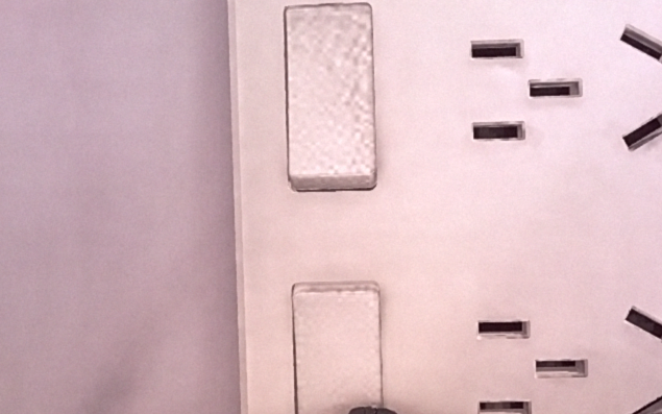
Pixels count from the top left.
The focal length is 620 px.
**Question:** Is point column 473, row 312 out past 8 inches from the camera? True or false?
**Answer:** False

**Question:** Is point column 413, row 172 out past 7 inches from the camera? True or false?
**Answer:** False

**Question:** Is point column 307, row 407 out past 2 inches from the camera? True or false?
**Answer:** True

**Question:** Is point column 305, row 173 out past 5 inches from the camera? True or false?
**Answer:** False

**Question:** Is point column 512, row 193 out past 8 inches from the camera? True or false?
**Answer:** False

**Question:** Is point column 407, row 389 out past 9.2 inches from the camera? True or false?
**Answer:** False

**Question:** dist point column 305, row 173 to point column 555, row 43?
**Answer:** 2 inches

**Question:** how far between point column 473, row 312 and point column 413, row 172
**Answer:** 1 inch

